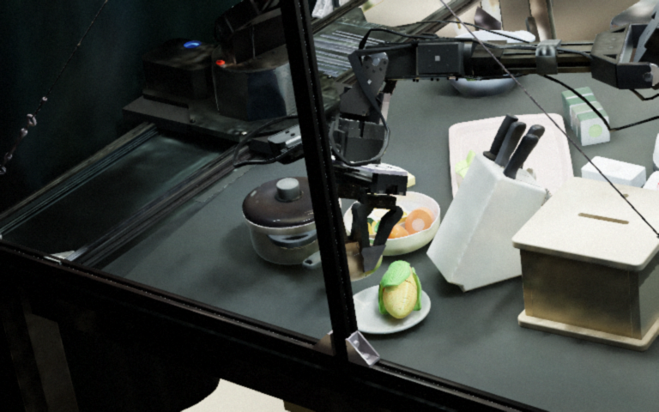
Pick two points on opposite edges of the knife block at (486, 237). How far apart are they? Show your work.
True size: about 14.0 cm
Edges: (461, 289), (515, 179)
Size in pixels = sqrt((515 - 461)^2 + (289 - 179)^2) = 123 px
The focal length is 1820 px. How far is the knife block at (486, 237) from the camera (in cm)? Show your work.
Depth = focal length * true size / size in pixels = 1820 * 14.0 / 123 = 207.2 cm
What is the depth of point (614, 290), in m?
1.895
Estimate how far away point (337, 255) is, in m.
1.874
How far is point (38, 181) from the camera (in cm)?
243.7
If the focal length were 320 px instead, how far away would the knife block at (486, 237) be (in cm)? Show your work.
Depth = focal length * true size / size in pixels = 320 * 14.0 / 123 = 36.4 cm
